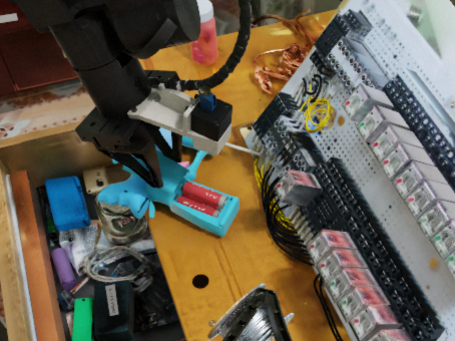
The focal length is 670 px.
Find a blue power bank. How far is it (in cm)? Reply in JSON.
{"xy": [66, 200], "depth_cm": 91.3}
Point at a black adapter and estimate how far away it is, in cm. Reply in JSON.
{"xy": [109, 311], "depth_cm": 79.8}
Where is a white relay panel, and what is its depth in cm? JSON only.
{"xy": [421, 291], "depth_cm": 62.7}
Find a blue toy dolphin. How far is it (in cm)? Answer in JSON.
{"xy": [126, 194], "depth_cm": 74.1}
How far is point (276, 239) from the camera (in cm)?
75.1
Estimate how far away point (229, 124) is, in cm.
64.0
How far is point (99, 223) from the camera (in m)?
0.92
